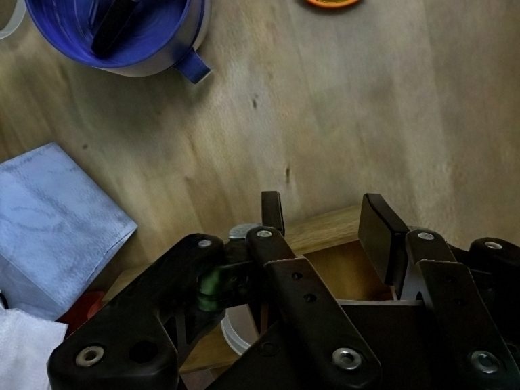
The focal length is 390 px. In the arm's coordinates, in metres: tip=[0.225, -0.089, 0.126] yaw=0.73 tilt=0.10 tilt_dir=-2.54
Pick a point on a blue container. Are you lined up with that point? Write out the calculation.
Blue container: pixel (187, 61)
Spot straight below the gripper: (305, 128)
Error right in the picture ≈ -0.091 m
Error up in the picture ≈ 0.053 m
Picture right, in the arm's axes = (cos(yaw), sin(yaw)) = (cos(0.73), sin(0.73)) = (0.745, 0.667)
Picture up, in the arm's axes = (-sin(yaw), cos(yaw)) = (-0.667, 0.745)
Move = error right · picture right + error up · picture up = -0.091 · (0.745, 0.667) + 0.053 · (-0.667, 0.745) = (-0.103, -0.021) m
Goal = tip + move = (0.225, -0.089) + (-0.103, -0.021) = (0.122, -0.110) m
Length of the move = √((-0.103)² + (-0.021)²) = 0.105 m
Lined up (within 0.02 m)? 0.105 ≥ 0.02, so no
